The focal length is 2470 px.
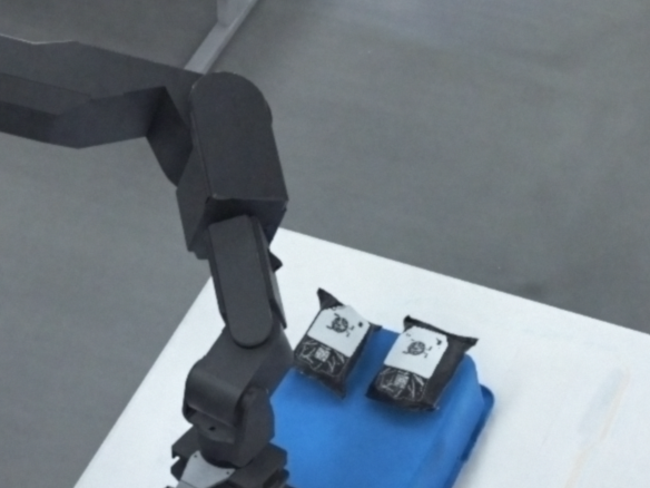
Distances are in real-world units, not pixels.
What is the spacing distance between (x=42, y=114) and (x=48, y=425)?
1372 millimetres

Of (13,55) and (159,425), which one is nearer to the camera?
(13,55)

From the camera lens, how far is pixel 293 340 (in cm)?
287.1

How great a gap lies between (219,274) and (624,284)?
1.711 m

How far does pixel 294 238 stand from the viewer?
9.838ft

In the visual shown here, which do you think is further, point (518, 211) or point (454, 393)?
point (518, 211)

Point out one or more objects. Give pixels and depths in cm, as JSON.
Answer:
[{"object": "black packet", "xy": [327, 359], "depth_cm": 269.1}]

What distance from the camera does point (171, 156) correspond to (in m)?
2.551

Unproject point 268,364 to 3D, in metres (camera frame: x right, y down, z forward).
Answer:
(-0.054, 0.117, 2.393)

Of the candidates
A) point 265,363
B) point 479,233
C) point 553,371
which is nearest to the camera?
point 265,363

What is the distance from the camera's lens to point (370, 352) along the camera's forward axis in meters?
2.744

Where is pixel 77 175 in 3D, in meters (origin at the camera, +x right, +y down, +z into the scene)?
(-0.422, -0.117, 4.216)

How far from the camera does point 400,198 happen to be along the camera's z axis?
4.181m

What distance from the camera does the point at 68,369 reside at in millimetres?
3880

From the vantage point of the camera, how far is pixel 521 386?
2.822m

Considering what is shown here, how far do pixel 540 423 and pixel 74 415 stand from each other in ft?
3.962

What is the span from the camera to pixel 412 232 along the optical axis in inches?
162.22

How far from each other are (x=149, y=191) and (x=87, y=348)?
38.2 centimetres
